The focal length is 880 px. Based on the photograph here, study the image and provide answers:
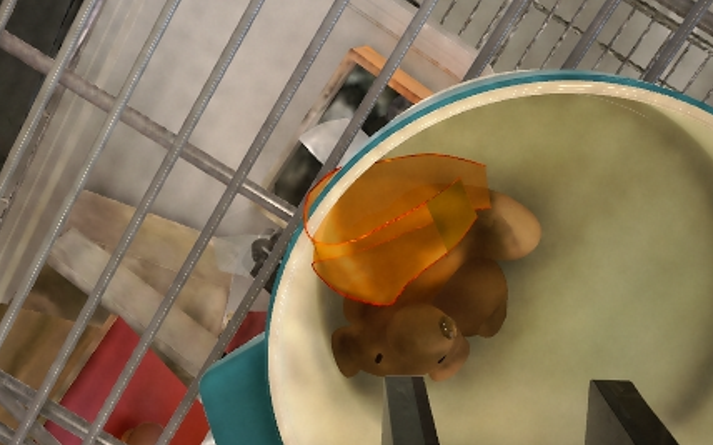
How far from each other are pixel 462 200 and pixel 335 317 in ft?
0.206

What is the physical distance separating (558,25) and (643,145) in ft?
2.362

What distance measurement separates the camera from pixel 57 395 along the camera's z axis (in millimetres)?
441

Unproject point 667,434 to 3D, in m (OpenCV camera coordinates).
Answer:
(0.051, 0.034, 0.145)

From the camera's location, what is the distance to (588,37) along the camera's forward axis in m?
0.230

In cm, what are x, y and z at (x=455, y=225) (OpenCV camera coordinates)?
(2.4, 0.1, 21.2)

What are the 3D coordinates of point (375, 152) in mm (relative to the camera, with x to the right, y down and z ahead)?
(4, -14, 180)

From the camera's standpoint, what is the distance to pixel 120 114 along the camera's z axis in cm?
24.8

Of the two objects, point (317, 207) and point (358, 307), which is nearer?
point (317, 207)

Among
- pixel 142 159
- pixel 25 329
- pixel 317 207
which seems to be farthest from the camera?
pixel 142 159

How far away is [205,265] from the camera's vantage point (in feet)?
2.082

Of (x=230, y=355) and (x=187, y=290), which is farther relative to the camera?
(x=187, y=290)

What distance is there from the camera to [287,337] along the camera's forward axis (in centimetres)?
20.4

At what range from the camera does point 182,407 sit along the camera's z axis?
0.269 metres

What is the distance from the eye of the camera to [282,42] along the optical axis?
25.66 inches

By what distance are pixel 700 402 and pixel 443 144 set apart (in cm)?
10.1

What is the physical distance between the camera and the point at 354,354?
0.234 m

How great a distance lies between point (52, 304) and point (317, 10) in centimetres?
27.8

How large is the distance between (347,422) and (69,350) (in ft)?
0.299

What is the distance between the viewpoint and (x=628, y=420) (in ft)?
0.489

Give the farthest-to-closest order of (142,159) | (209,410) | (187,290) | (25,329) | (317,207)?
(142,159), (187,290), (25,329), (209,410), (317,207)

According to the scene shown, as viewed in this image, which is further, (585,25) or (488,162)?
(585,25)

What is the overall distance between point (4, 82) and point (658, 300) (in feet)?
1.700
